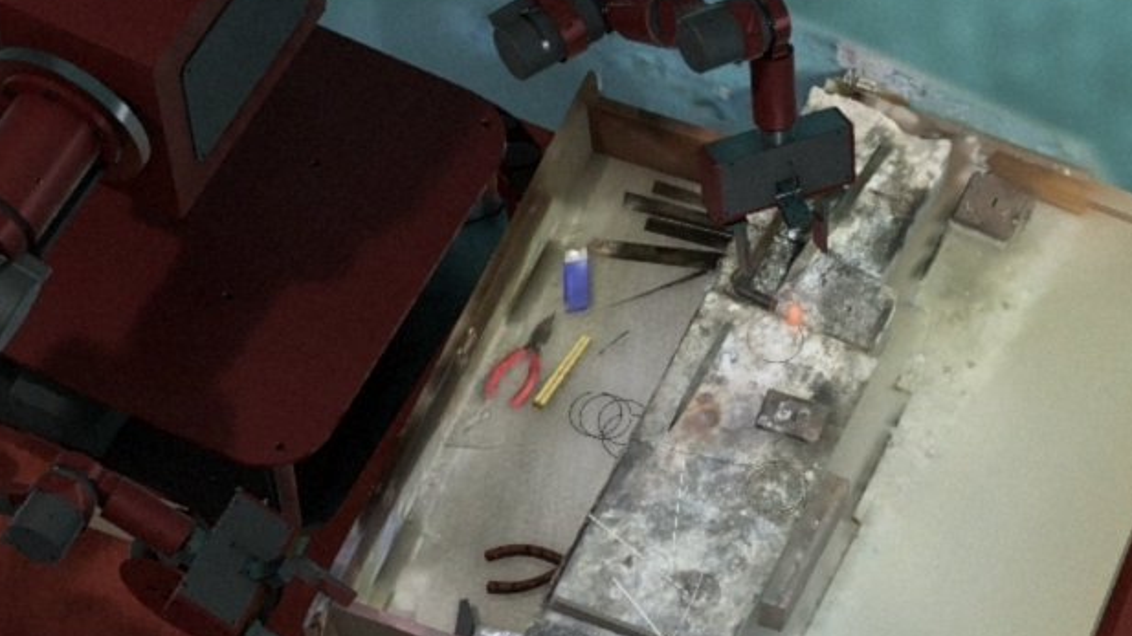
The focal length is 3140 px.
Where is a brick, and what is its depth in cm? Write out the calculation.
Location: (775, 607)
Edge pixels: (765, 627), (842, 478)
Size in the image = √((842 − 765)² + (627 − 478)²) = 168 px
Real size ≈ 18.1 cm
Distance = focal length × real size / size in the image = 3140 × 18.1 / 168 = 338.3 cm
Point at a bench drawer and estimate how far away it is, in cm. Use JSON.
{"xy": [421, 563], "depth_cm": 350.8}
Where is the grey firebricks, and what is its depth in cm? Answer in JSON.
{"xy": [865, 233], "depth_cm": 351.9}
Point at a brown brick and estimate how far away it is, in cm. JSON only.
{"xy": [997, 211], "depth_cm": 361.0}
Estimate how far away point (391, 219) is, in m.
3.52
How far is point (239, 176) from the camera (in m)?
3.53
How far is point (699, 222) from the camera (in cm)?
374.1
